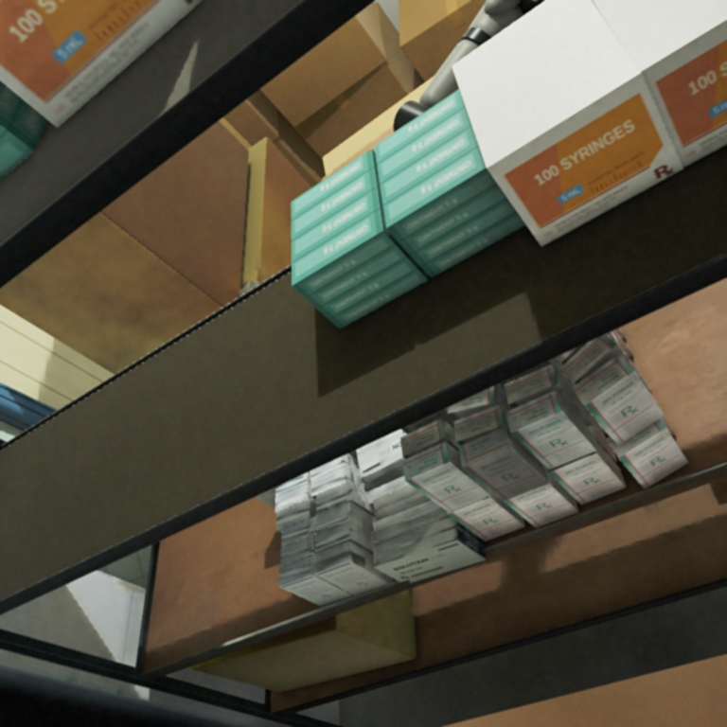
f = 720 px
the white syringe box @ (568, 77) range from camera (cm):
66.7
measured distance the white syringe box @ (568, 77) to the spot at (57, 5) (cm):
44.2
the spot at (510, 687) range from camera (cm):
164.7
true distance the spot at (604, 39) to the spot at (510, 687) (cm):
143.8
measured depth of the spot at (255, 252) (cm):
160.4
